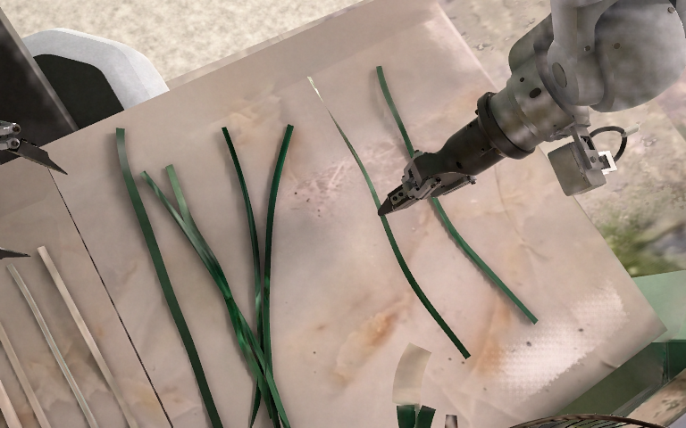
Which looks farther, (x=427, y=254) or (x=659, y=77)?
(x=427, y=254)

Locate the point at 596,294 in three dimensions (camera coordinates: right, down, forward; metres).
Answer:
(0.336, 0.107, 0.654)

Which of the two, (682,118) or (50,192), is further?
(682,118)

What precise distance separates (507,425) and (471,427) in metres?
0.046

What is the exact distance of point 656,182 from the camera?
139.6 centimetres

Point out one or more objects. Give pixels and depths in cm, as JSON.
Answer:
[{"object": "green strip", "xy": [425, 301], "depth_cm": 57.2}, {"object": "beige plastic strip", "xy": [62, 366], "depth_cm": 54.3}]

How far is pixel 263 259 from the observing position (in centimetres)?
60.7

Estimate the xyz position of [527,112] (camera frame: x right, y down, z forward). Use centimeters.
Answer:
(15.8, -8.7, 42.2)

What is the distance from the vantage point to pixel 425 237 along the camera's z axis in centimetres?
64.4

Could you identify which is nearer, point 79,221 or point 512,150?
point 512,150

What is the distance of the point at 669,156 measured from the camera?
1424 millimetres

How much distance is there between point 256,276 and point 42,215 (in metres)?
0.264

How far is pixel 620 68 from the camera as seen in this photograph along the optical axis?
14.24 inches

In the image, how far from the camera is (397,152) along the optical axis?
0.672 metres

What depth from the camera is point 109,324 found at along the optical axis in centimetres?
56.4

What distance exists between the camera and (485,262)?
64.6 centimetres

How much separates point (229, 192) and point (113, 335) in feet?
0.699

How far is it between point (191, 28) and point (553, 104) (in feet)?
4.051
